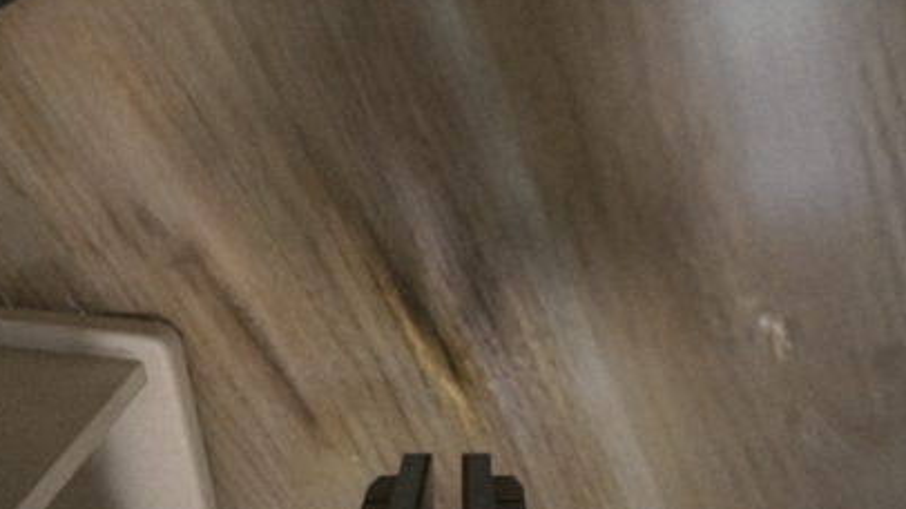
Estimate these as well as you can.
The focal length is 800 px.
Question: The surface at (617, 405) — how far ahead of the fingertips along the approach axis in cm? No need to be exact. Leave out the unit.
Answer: 5

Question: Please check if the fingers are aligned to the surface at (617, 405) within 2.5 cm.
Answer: No.

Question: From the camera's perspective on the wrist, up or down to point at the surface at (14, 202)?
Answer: up

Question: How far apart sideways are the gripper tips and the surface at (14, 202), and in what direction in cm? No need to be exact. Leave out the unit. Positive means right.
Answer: -13

